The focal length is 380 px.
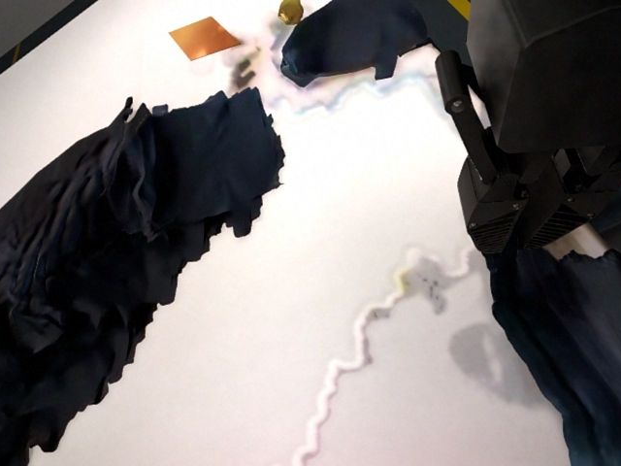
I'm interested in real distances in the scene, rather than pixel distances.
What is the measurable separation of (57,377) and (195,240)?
298 mm

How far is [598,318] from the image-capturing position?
26.9cm

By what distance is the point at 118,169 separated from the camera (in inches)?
28.51

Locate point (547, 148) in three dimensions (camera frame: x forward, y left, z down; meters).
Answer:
(0.117, -0.075, -0.027)

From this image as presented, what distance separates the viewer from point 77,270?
2.055 feet

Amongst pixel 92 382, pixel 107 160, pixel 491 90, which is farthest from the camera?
pixel 107 160

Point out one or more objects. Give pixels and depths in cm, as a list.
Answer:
- orange card (188, 36): 94.2 cm

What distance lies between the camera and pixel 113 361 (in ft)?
1.954

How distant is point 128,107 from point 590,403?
1000 millimetres

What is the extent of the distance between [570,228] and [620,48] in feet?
0.414

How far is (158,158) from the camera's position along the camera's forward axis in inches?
27.60

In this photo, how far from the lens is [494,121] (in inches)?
4.62

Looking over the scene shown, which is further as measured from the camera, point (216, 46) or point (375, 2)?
point (216, 46)

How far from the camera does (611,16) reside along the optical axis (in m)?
0.081

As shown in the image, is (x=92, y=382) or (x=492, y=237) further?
(x=92, y=382)

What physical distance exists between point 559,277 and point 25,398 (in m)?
0.730

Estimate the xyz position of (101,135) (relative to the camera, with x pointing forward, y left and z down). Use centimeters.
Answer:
(87.6, 47.5, -22.2)

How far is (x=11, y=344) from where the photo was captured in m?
0.621
